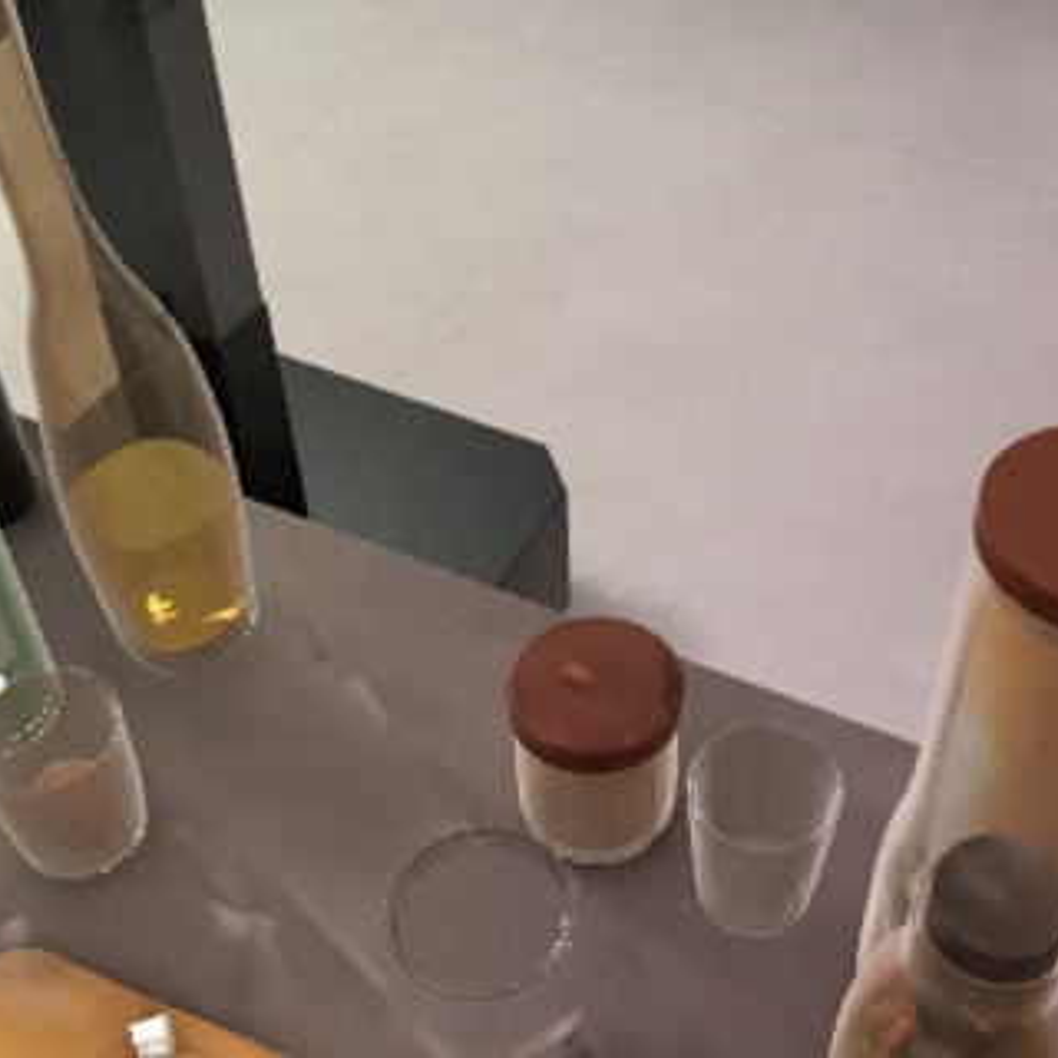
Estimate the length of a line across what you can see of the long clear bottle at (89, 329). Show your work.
Real span ≈ 6.7 cm
Edges: (26, 346), (167, 310)
Apparent span = √((167 - 26)² + (346 - 310)²) = 146 px
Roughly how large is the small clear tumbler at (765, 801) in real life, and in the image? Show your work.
Real span ≈ 11.0 cm
Edges: (765, 724), (765, 935)
Apparent span = 935 - 724 = 211 px
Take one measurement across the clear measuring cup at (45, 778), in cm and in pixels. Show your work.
Real span ≈ 8.0 cm
Edges: (0, 822), (122, 704)
Apparent span = √((122 - 0)² + (822 - 704)²) = 170 px
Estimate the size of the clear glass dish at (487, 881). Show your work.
Real span ≈ 9.9 cm
Edges: (413, 981), (548, 846)
Apparent span = √((548 - 413)² + (981 - 846)²) = 191 px
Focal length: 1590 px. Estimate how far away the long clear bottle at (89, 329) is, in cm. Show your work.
Distance from the camera = focal length · real span / apparent span = 1590 · 6.7 / 146 = 73.0 cm
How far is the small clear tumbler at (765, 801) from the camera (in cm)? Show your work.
Distance from the camera = focal length · real span / apparent span = 1590 · 11.0 / 211 = 82.9 cm
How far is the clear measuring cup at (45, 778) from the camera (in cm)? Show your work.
Distance from the camera = focal length · real span / apparent span = 1590 · 8.0 / 170 = 74.8 cm
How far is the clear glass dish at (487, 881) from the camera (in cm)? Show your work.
Distance from the camera = focal length · real span / apparent span = 1590 · 9.9 / 191 = 82.4 cm
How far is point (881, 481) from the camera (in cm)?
233.8
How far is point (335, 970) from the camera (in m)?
0.80
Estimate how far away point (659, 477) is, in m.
2.31
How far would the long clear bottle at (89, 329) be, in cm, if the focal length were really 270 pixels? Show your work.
Distance from the camera = focal length · real span / apparent span = 270 · 6.7 / 146 = 12.4 cm
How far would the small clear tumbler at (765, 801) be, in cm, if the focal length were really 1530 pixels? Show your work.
Distance from the camera = focal length · real span / apparent span = 1530 · 11.0 / 211 = 79.8 cm
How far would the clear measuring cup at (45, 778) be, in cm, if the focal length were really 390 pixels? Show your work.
Distance from the camera = focal length · real span / apparent span = 390 · 8.0 / 170 = 18.4 cm
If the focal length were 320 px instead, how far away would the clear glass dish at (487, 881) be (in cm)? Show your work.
Distance from the camera = focal length · real span / apparent span = 320 · 9.9 / 191 = 16.6 cm
